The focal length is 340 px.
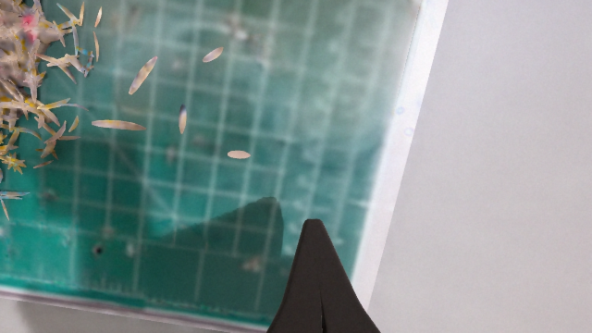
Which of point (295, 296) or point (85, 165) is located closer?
point (295, 296)

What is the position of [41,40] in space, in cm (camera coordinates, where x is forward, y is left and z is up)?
(11.2, 8.3, 4.1)

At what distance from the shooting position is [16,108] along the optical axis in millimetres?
117

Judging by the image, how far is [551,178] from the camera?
130mm

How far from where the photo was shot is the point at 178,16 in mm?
114

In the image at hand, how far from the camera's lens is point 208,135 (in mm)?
123

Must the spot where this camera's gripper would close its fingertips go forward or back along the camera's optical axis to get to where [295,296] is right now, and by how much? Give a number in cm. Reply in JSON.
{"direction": "back", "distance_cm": 3.4}

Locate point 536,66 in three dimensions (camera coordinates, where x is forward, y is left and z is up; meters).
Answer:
(0.121, -0.085, 0.035)

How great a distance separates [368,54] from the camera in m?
0.117

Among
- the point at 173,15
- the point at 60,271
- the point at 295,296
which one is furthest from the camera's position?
the point at 60,271

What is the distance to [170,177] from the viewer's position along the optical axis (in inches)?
4.99

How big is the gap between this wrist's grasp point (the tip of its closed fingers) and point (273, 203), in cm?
3.1

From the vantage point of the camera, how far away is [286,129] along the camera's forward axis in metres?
0.123

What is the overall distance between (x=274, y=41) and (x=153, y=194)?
0.234ft

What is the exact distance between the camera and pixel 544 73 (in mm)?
122

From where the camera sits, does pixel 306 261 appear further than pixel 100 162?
No

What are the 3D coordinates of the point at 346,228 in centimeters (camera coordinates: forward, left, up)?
(13.2, -1.9, -2.4)

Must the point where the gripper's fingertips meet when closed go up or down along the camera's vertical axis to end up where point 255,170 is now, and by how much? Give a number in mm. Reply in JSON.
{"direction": "up", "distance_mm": 18}

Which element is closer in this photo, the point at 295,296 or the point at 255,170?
the point at 295,296

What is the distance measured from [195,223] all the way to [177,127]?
37mm

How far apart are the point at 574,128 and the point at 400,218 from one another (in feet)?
0.233

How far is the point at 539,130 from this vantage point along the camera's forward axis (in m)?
0.126

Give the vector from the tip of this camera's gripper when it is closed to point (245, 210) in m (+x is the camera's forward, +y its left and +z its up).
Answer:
(0.028, 0.024, 0.003)

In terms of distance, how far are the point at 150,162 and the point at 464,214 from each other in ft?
0.397

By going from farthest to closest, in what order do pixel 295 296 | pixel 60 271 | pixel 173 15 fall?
pixel 60 271, pixel 173 15, pixel 295 296

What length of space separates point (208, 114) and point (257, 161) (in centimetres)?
2.4

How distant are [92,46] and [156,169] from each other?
0.153 feet
